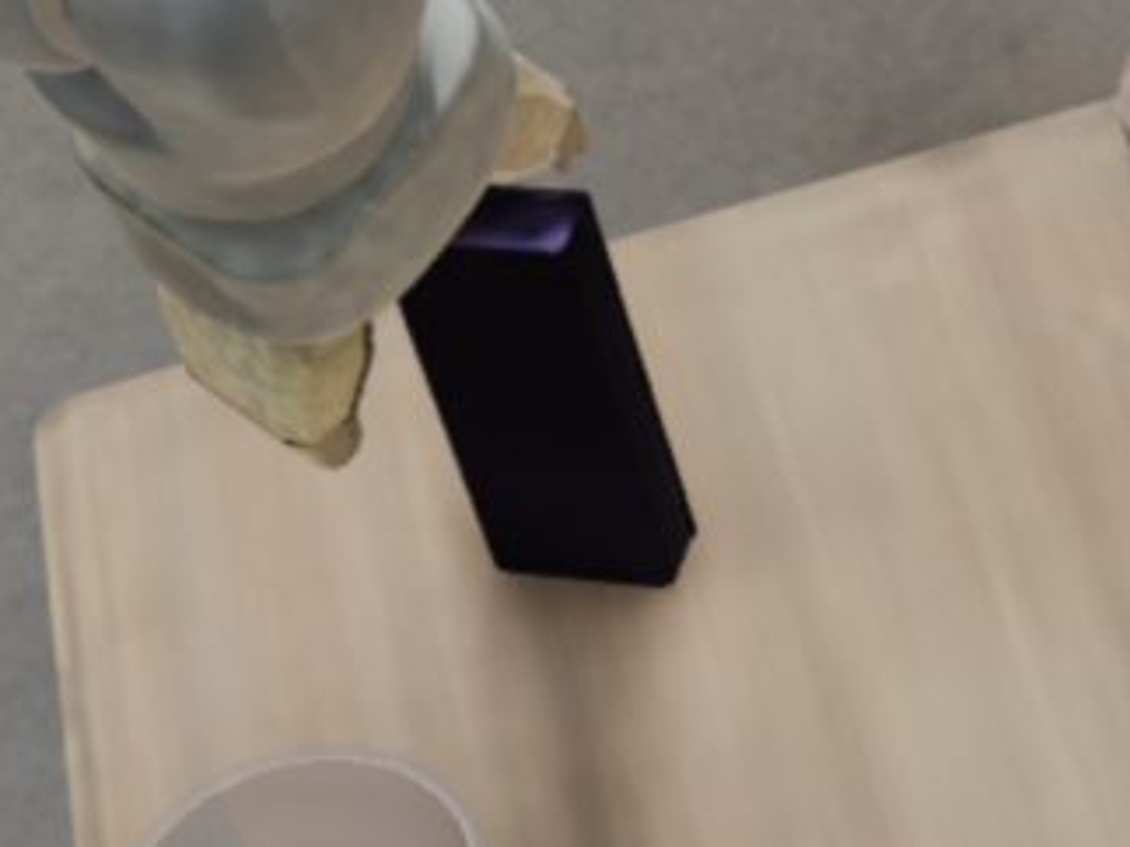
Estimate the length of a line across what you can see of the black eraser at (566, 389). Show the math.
Physical size ≈ 6.0 cm
Edges: (444, 430), (642, 364)
Size in the image = √((642 − 444)² + (430 − 364)²) = 209 px
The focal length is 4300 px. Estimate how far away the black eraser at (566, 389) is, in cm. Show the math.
Depth = focal length × physical size ÷ size in the image = 4300 × 6.0 ÷ 209 = 123.4 cm
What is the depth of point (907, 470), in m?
1.235
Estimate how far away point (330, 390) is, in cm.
101.4
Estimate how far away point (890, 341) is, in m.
1.274
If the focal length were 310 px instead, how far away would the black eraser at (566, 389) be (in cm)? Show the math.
Depth = focal length × physical size ÷ size in the image = 310 × 6.0 ÷ 209 = 8.9 cm
